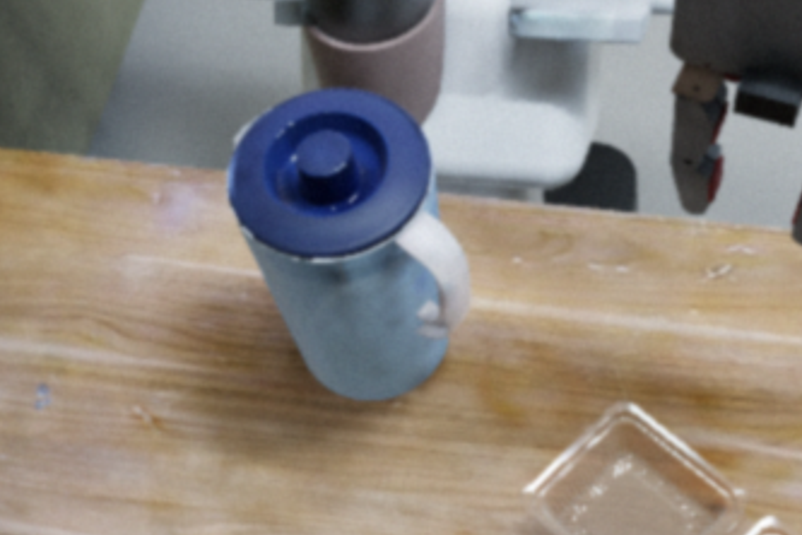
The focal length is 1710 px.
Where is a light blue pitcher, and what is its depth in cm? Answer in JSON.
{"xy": [367, 302], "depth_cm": 134.0}
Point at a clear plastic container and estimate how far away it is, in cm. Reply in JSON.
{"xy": [637, 528], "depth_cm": 138.4}
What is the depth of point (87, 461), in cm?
152.8
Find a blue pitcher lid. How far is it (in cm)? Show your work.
Pixel: (362, 184)
Endpoints: (229, 173), (431, 173)
Span in the image = 431 - 229 = 202 px
Physical span ≈ 15.8 cm
Distance from the camera = focal length × physical span / span in the image = 1710 × 15.8 / 202 = 133.8 cm
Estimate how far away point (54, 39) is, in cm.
266.2
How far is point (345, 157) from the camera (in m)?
1.299
